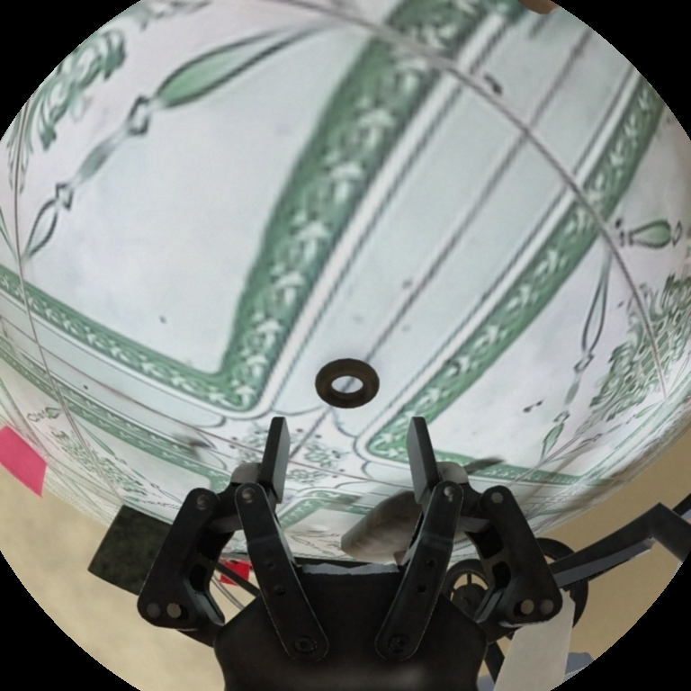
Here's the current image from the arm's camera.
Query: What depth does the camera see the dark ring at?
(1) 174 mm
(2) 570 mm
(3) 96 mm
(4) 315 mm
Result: (1) 174 mm
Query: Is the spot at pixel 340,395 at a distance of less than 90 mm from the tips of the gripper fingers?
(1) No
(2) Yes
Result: (2) Yes
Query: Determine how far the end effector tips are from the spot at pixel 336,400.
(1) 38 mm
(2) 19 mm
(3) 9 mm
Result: (1) 38 mm
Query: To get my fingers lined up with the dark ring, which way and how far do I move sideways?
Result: 5 mm to the left
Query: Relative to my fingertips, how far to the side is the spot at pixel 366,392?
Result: 11 mm to the right
